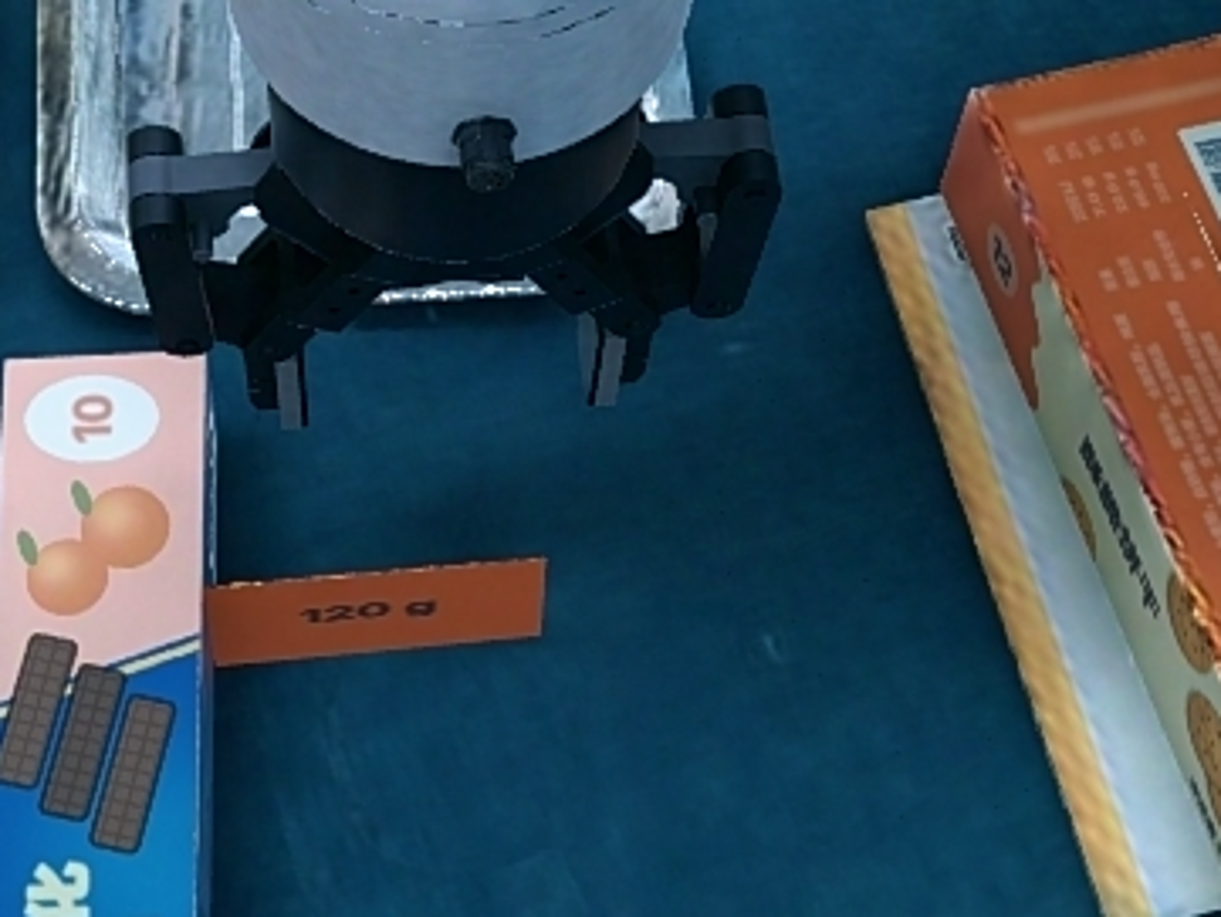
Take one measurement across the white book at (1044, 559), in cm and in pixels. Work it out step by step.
True size: about 2.9 cm
Endpoints: (988, 583), (1085, 543)
Size in pixels = sqrt((1085 - 988)^2 + (583 - 543)^2) = 105 px
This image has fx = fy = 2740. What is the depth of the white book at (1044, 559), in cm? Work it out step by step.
Depth = focal length * true size / size in pixels = 2740 * 2.9 / 105 = 75.7 cm
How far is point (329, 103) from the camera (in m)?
0.488
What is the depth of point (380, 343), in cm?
75.9
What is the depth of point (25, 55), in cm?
80.8
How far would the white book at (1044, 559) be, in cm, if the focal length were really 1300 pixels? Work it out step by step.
Depth = focal length * true size / size in pixels = 1300 * 2.9 / 105 = 35.9 cm
